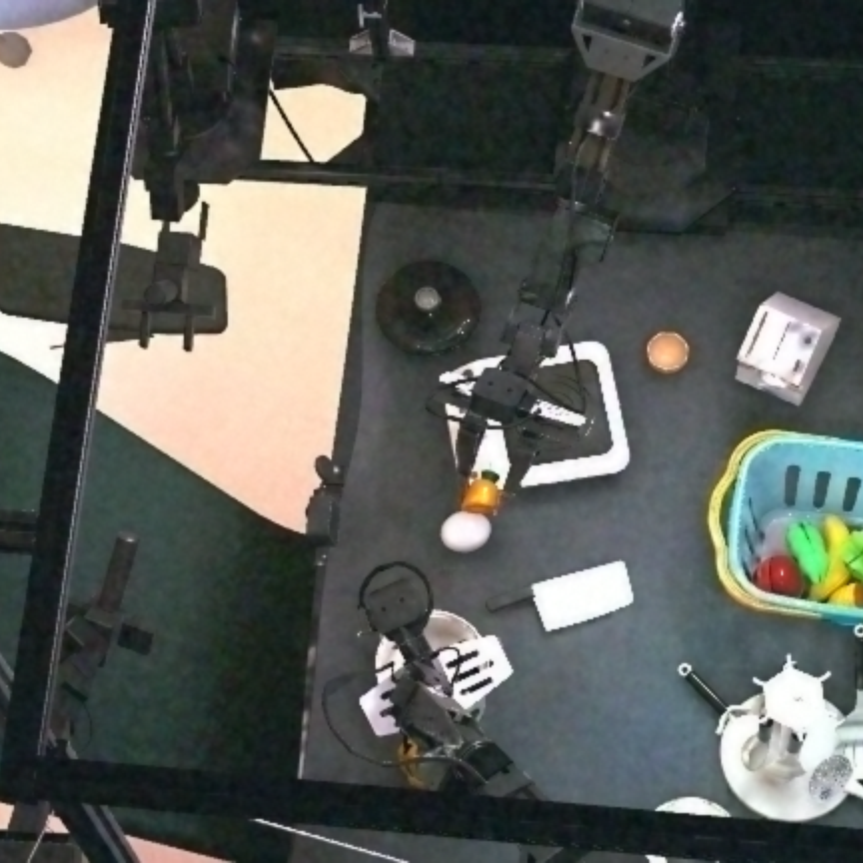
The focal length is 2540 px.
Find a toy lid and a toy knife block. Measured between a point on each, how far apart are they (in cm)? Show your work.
Toy lid: pixel (442, 316), depth: about 282.1 cm
Toy knife block: pixel (804, 338), depth: about 264.3 cm
Gap across the image: about 36.0 cm
Depth gap = 282.1 - 264.3 = 17.8 cm
Total distance = sqrt(gap across the image^2 + depth gap^2) = sqrt(36.0^2 + 17.8^2) = 40.2 cm
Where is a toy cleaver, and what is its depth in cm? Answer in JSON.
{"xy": [588, 584], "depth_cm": 269.6}
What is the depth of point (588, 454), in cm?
272.2
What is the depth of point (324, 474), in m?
2.75
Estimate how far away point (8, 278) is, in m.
2.98
